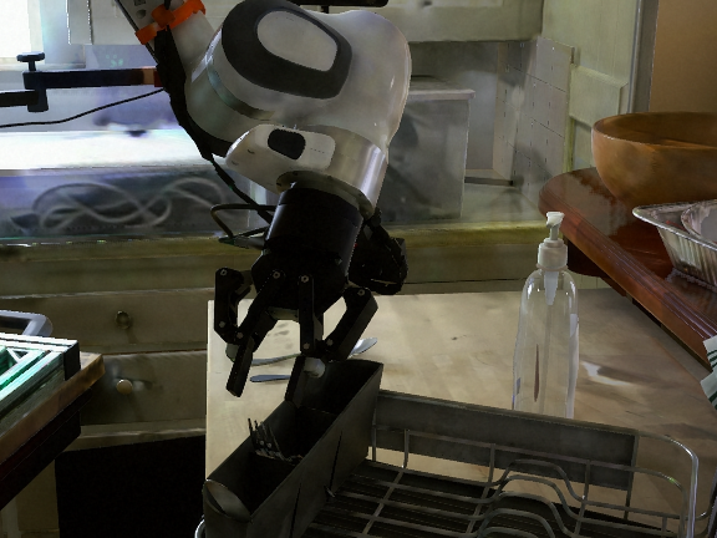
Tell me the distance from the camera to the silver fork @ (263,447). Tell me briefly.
It's about 833 mm away.
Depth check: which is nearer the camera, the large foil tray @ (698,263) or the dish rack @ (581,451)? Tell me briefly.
The nearer one is the dish rack.
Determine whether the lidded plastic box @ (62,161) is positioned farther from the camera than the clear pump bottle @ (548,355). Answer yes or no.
yes
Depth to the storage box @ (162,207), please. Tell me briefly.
Roughly 2030 mm.
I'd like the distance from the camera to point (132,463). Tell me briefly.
2000 mm, roughly.
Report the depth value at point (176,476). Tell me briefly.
2028 mm.
